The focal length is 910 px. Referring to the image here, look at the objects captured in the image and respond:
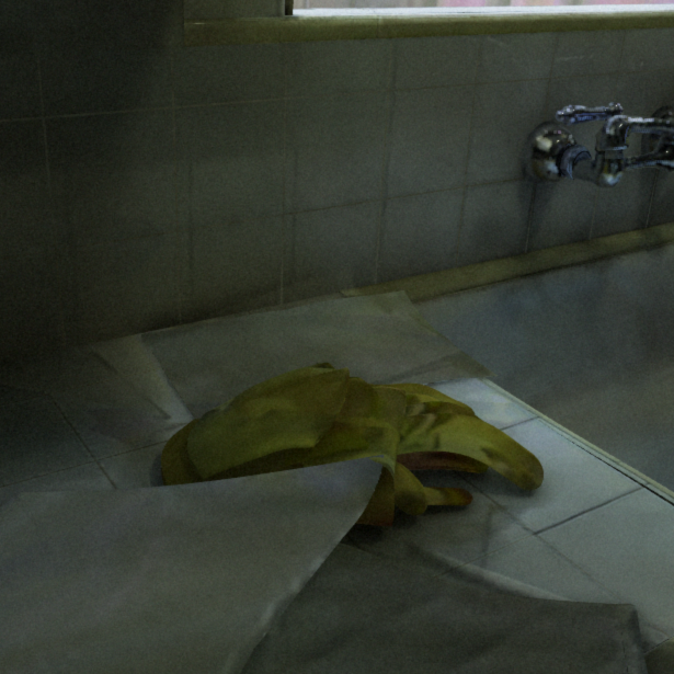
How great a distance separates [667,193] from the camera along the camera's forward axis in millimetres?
1198

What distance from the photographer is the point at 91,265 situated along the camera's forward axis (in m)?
0.780

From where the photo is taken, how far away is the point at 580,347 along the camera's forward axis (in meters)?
1.126

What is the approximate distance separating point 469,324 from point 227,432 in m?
0.469

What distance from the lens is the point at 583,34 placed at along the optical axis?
3.283 ft

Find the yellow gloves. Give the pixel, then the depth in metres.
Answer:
[438, 424], 0.622 metres

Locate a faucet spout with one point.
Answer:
(619, 134)

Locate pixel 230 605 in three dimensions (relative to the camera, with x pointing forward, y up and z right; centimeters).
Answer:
(46.8, -13.8, -5.5)

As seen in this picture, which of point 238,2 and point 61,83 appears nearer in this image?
point 61,83

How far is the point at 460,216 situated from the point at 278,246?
0.233 m

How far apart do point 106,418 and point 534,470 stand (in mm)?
322

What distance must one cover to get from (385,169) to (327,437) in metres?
0.402

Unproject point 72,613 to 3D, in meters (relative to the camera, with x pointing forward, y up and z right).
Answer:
(0.474, -0.144, -0.138)

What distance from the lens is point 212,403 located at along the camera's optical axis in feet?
2.351

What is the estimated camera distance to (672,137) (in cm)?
99.6

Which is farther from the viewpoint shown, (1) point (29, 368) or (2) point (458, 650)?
(1) point (29, 368)

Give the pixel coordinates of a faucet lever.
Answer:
[584, 115]

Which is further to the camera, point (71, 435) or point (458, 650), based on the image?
point (71, 435)

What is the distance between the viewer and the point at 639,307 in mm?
1178

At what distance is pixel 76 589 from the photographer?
1.615 ft
